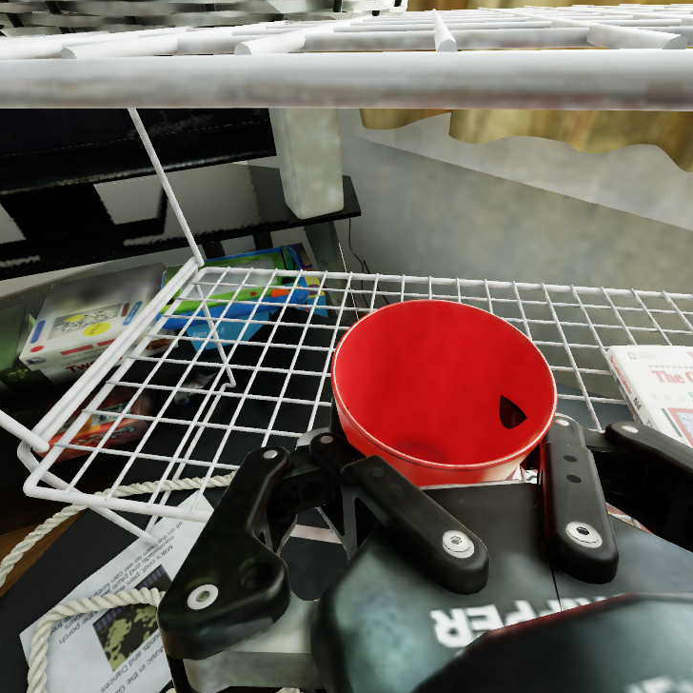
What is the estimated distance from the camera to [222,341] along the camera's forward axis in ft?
0.983

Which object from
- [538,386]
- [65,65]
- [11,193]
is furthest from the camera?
[11,193]

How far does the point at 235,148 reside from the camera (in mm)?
714

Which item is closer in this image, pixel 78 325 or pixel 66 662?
pixel 66 662

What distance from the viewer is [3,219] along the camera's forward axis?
2.323 ft

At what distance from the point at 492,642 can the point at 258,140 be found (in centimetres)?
83.9

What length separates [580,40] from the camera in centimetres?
6.1

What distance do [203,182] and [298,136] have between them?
0.389 meters

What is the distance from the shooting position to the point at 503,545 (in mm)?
74

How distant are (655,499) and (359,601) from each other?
10.5cm

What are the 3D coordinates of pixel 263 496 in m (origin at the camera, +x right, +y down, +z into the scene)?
(-0.022, 0.040, 0.094)

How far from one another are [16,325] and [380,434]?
3.183 ft

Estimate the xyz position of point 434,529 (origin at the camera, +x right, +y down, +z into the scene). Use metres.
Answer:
(0.018, 0.038, 0.072)

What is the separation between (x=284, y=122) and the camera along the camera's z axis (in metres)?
0.565

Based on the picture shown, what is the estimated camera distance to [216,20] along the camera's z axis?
11.6 centimetres

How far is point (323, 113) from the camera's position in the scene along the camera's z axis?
1.888 feet

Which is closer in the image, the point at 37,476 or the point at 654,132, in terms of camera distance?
the point at 37,476
